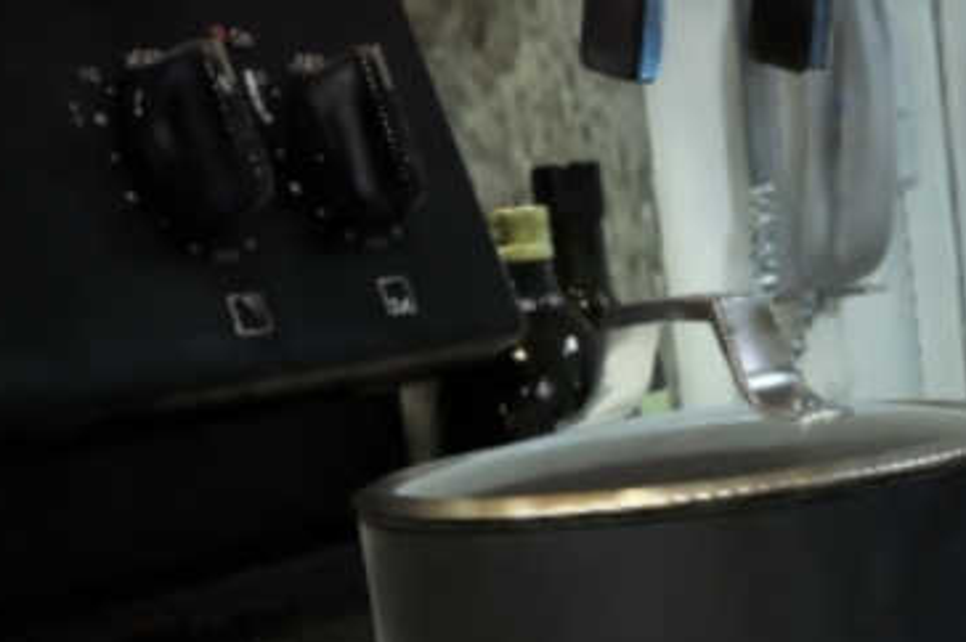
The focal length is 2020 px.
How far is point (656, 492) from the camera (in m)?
0.438
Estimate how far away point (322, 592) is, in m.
0.690
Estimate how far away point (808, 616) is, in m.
0.444
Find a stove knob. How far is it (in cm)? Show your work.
Pixel: (173, 99)
Opposite edges: (155, 58), (224, 238)
Size in pixels = sqrt((224 - 155)**2 + (238 - 58)**2) = 193 px
Real size ~ 5.6 cm
Depth = focal length * real size / size in pixels = 2020 * 5.6 / 193 = 58.6 cm
